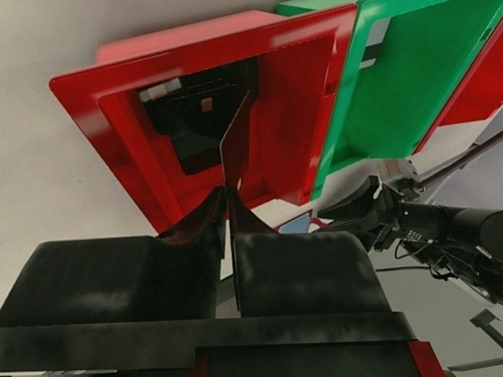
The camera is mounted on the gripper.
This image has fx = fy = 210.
<question>need to line the fingers up with the green bin located at (432,39), which way, left or right?</question>
<answer>Right.</answer>
<question>Along the approach axis, how far is the red bin located at (470,96) ahead of the jaws?</question>
<answer>~123 mm.</answer>
<question>After a 60 mm push forward along its pointing axis, is the end effector still shy of the green bin located at (432,39)? (Y/N)</question>
<answer>Y.</answer>
